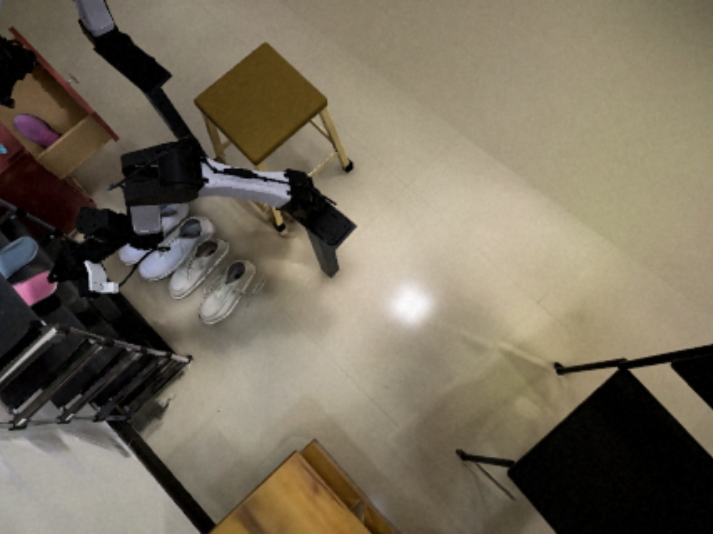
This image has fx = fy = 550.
The point at <237, 219> has a depth from the camera of 6.1 feet.
Looking at the black chair at pixel <573, 469> and the off-white sneaker at pixel <206, 264>, the camera sits closer to the black chair.
Between the pink insole at pixel <34, 296> and the brown stool at pixel <247, 94>, the more distant from the lens is the brown stool.
